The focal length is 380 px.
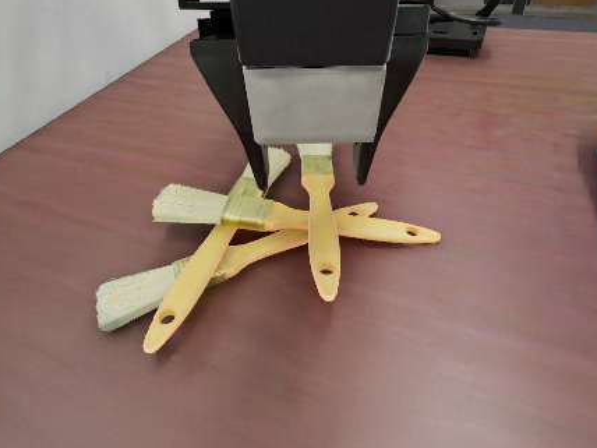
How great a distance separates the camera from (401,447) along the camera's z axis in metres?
0.16

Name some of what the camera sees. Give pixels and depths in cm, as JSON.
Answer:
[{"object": "yellow paintbrush", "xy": [321, 159], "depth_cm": 26.7}]

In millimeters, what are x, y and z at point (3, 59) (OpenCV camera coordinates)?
(-249, -141, 332)

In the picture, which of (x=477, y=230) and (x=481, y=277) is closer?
(x=481, y=277)

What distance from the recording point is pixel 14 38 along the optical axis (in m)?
0.33

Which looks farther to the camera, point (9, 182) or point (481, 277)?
point (9, 182)

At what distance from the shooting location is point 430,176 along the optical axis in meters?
0.27

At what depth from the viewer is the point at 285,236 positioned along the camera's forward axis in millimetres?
232

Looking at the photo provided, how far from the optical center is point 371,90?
0.08 metres

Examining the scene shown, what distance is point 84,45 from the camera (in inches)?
15.53

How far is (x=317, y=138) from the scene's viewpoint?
8.8 centimetres

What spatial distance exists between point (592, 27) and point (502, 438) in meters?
1.29

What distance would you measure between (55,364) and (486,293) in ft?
0.73

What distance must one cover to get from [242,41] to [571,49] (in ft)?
1.47

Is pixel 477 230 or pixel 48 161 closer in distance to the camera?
pixel 477 230

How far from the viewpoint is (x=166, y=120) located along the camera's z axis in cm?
36.1

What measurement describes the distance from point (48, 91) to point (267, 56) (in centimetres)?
39.6

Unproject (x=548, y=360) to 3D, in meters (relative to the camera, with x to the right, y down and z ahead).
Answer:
(0.114, 0.062, 0.170)
